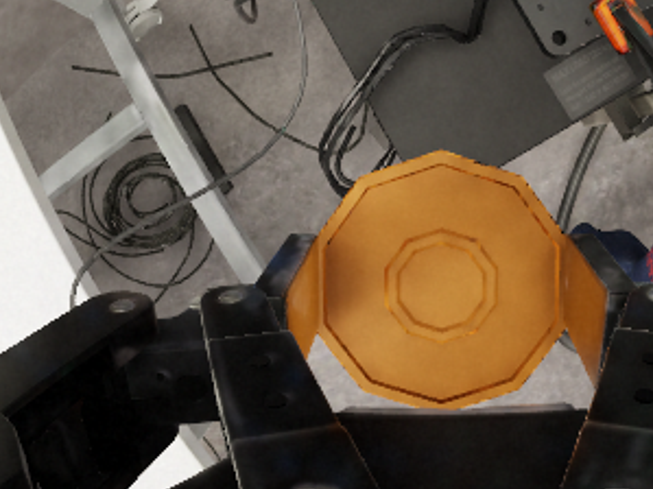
Roughly how far is the light orange cap near column 435, row 291 from the spot at pixel column 363, row 3 in the actual scene?
A) 30.3 inches B) 12.7 inches C) 46.8 inches D) 19.7 inches
Answer: B)
How far back from the lens is the light orange cap near column 435, row 291?
A) 9.9 inches B) 3.1 inches C) 5.6 inches D) 1.8 inches
Answer: C)
Which is nearest the camera out of the spot at pixel column 175, row 12 and the spot at pixel column 36, row 276?
A) the spot at pixel column 175, row 12 B) the spot at pixel column 36, row 276
Answer: B)
Work out whether the spot at pixel column 398, row 22 or the spot at pixel column 42, row 446 is the more distant one.
A) the spot at pixel column 42, row 446 B) the spot at pixel column 398, row 22
Answer: B)
